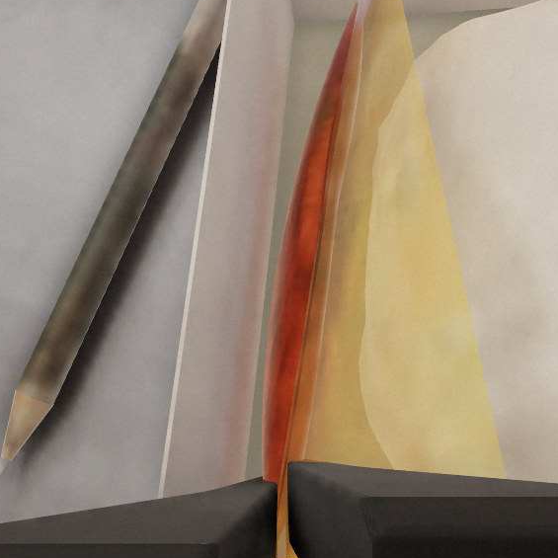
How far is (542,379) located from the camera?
0.083 m

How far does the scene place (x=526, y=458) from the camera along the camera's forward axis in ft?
0.290

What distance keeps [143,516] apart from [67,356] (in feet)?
0.305

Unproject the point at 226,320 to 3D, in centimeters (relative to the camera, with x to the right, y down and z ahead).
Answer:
(-0.7, 0.6, 11.0)

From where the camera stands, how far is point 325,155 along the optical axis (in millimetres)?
109

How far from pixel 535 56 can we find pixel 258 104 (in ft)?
0.153

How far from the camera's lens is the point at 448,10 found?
0.487 feet

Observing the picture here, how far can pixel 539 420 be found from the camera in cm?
8.4

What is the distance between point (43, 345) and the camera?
0.144 m

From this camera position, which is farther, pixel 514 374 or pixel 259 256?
pixel 259 256

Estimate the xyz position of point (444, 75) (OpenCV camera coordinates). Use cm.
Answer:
(2.1, -2.6, 9.9)

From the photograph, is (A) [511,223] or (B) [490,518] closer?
(B) [490,518]

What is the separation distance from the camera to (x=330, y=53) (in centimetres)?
15.3

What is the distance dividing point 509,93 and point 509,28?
11 mm

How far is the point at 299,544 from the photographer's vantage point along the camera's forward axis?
0.263 ft

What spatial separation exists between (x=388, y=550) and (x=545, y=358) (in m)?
0.050

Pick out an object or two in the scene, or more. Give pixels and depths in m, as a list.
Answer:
- sauce packet (365, 374): 0.094 m
- dark pencil (105, 228): 0.148 m

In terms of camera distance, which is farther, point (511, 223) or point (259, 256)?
point (259, 256)
